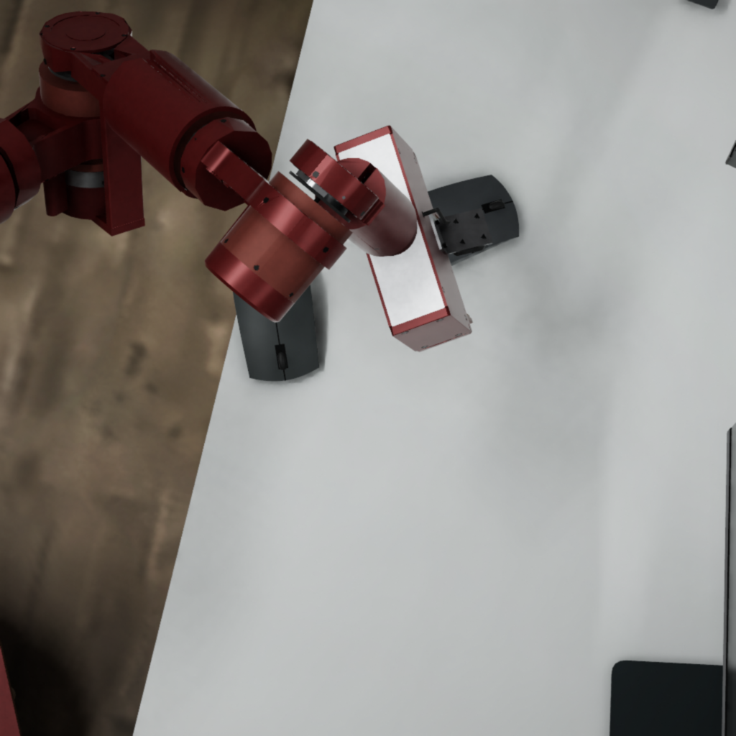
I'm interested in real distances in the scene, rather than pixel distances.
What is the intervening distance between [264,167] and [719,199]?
18.93 inches

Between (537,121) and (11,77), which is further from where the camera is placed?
(11,77)

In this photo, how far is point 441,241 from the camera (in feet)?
4.603

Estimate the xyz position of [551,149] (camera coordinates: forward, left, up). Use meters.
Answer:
(1.632, -0.150, 0.178)

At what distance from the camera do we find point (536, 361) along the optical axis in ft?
5.242

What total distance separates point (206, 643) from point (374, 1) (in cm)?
54.6

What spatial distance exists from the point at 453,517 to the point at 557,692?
0.158 metres

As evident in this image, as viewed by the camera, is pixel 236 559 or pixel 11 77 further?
pixel 11 77

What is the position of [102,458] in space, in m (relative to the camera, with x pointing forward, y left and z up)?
(2.372, 0.316, -0.107)

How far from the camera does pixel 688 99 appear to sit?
1.637 meters

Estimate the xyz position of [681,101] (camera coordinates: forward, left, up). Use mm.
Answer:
(1637, -257, 218)

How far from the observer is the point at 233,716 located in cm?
155.1

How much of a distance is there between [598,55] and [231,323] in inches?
33.69

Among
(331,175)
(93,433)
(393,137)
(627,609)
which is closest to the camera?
(331,175)

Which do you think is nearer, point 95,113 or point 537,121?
point 95,113

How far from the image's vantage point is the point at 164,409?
2.381 m

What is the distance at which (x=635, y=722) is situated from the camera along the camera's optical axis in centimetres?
153.5

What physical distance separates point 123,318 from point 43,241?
14.0cm

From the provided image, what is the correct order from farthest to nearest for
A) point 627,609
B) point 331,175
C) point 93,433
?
1. point 93,433
2. point 627,609
3. point 331,175

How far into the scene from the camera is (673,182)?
1623mm

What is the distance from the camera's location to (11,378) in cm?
239.5

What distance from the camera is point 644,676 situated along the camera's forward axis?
1541mm

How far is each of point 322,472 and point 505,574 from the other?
6.53 inches
